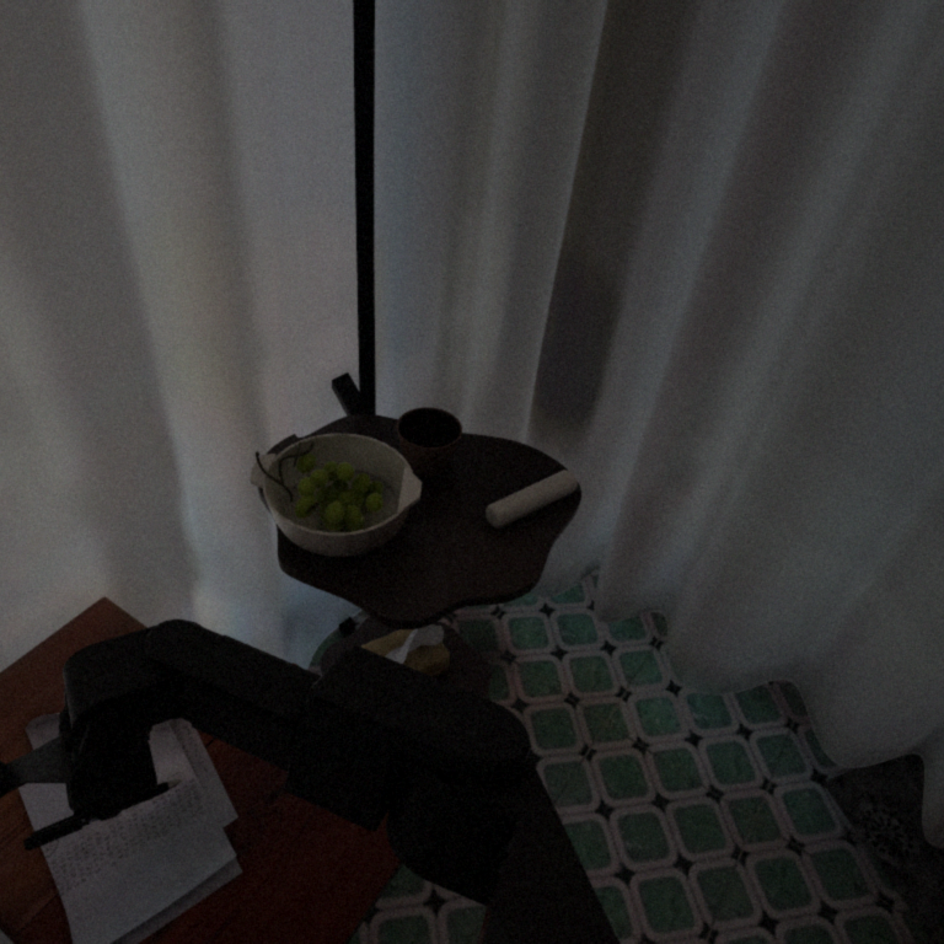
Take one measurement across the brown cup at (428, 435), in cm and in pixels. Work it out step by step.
Actual size ≈ 9.1 cm
Edge pixels: (428, 408), (428, 476)
Apparent size = 476 − 408 = 68 px
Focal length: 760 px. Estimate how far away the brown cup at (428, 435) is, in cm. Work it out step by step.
Depth = focal length × actual size ÷ apparent size = 760 × 9.1 ÷ 68 = 101.7 cm
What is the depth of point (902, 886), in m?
1.28
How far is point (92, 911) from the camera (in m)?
0.70
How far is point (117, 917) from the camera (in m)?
0.70
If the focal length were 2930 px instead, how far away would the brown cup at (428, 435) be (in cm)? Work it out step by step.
Depth = focal length × actual size ÷ apparent size = 2930 × 9.1 ÷ 68 = 392.1 cm
